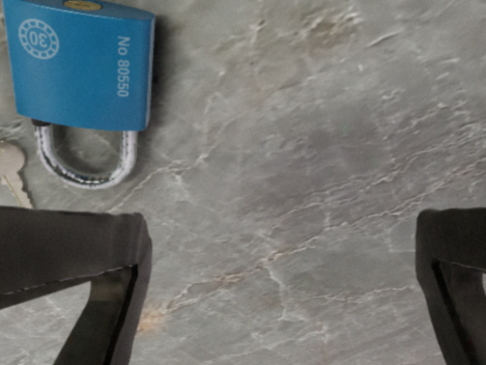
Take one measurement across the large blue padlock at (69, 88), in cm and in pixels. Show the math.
True size ≈ 3.8 cm
Edge pixels: (13, 86), (151, 93)
Apparent size = sqrt((151 - 13)^2 + (93 - 86)^2) = 138 px
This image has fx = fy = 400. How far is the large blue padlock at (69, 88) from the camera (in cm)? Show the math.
Depth = focal length * true size / apparent size = 400 * 3.8 / 138 = 11.0 cm
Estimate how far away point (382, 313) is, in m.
0.21
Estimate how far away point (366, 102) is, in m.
0.14
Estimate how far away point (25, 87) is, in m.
0.11
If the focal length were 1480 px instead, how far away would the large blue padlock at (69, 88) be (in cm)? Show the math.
Depth = focal length * true size / apparent size = 1480 * 3.8 / 138 = 40.8 cm
